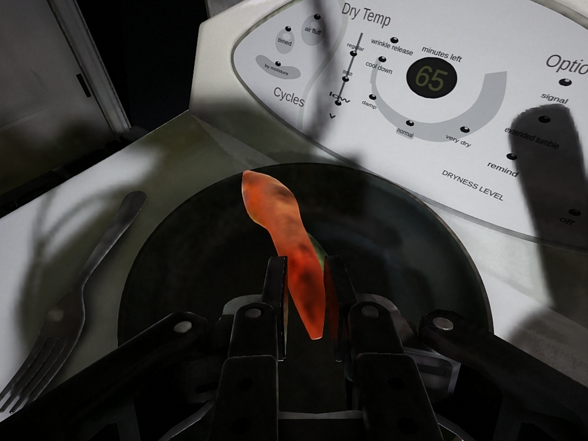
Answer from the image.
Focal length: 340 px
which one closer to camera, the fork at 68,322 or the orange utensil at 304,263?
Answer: orange utensil
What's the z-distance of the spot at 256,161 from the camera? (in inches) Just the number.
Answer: 12.5
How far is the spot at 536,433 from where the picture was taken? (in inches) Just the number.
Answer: 3.1
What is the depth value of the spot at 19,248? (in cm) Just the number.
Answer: 25.3
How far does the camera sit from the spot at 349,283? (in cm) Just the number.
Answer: 11.3
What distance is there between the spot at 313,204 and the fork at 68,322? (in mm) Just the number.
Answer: 183
